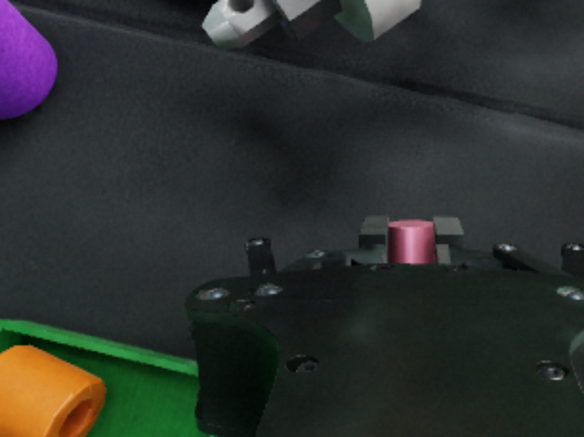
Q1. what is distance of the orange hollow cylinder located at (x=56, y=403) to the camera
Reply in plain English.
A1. Close to 21.2 centimetres.

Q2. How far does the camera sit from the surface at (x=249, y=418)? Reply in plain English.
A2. The depth is 10.6 centimetres.

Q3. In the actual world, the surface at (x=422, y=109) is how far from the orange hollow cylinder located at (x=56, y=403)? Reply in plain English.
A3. 17.6 centimetres or so.

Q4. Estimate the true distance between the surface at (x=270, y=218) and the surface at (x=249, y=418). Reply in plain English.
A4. My estimate is 14.1 centimetres.

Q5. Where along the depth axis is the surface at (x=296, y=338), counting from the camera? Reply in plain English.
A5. 9.1 centimetres from the camera.

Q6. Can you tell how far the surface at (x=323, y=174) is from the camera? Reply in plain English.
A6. It's roughly 24.1 centimetres from the lens.

